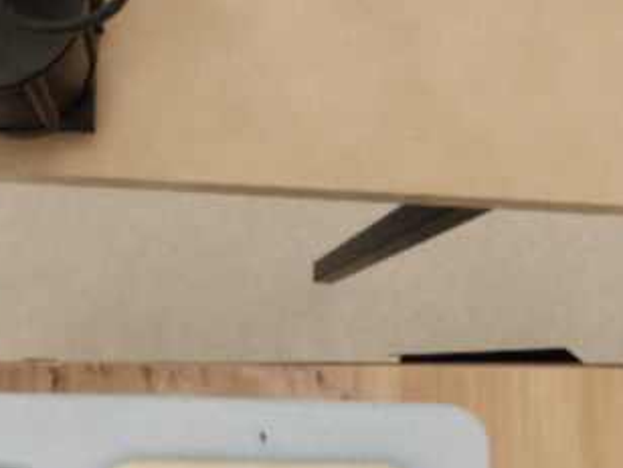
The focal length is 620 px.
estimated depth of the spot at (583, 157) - 43 centimeters
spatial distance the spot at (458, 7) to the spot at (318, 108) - 11 centimeters
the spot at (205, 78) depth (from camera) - 38 centimeters
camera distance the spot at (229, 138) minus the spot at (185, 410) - 15 centimeters
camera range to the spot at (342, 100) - 40 centimeters
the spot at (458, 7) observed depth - 43 centimeters
